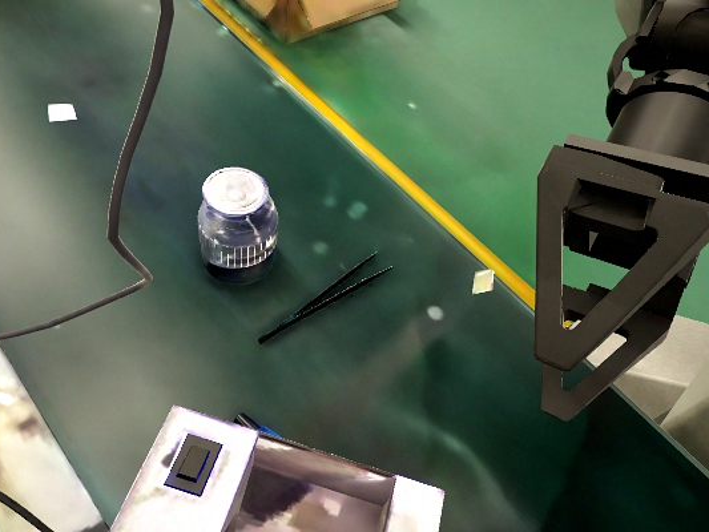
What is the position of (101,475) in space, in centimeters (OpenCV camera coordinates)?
(-15.6, 13.0, 35.3)

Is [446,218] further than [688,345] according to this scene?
Yes

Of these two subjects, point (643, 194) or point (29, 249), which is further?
point (29, 249)

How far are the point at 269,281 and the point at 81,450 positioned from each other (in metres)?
0.176

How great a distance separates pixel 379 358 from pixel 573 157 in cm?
24.5

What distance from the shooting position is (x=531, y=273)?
157.2 centimetres

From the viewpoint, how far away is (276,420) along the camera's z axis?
0.390m

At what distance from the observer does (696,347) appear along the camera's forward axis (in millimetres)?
931

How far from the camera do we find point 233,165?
52.5cm

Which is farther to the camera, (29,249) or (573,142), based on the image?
(29,249)

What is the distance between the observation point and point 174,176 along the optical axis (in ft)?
1.660

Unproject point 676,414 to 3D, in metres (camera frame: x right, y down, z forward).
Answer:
(0.381, 0.176, 0.657)

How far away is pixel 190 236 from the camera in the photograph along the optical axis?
18.52 inches

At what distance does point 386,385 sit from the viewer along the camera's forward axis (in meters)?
0.420

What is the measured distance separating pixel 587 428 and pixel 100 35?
1.992 ft

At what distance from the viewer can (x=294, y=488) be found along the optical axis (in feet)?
0.882

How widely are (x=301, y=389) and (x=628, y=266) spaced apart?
23.2 cm
